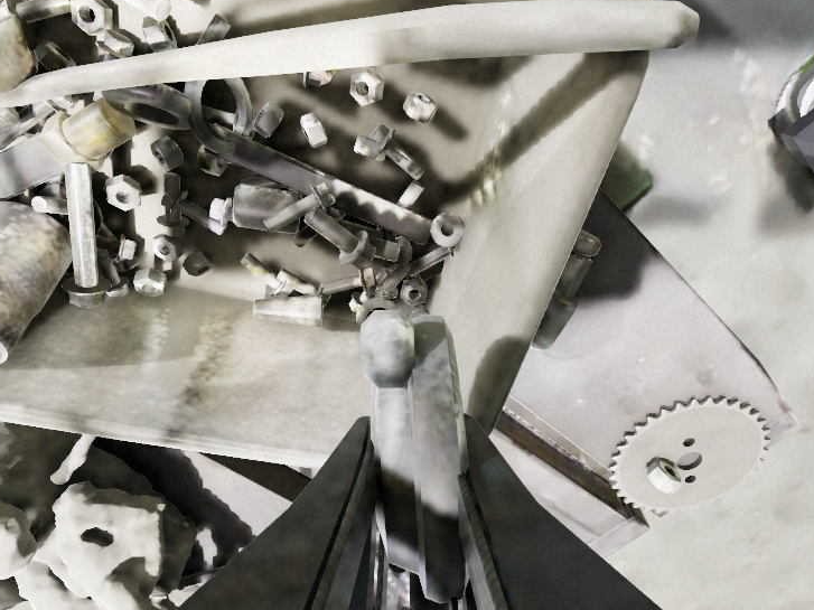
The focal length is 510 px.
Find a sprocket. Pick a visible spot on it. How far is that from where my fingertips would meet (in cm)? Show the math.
Where the fingertips would meet: at (411, 444), depth ~ 10.0 cm
Sprocket: at (733, 446), depth ~ 22.1 cm
Ahead = object depth - fingertip depth = 22.1 - 10.0 = 12.1 cm
Right of the fingertips ~ 13.7 cm
Down from the fingertips ~ 3.0 cm
Total distance = sqrt(ahead**2 + right**2 + down**2) = sqrt(12.1**2 + 13.7**2 + 3.0**2) = 18.5 cm
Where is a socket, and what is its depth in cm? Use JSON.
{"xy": [33, 257], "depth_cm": 12.9}
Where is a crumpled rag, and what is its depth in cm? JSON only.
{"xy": [9, 477], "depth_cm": 16.9}
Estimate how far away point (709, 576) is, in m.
0.84
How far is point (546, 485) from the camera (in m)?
0.23
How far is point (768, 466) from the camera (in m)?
0.71
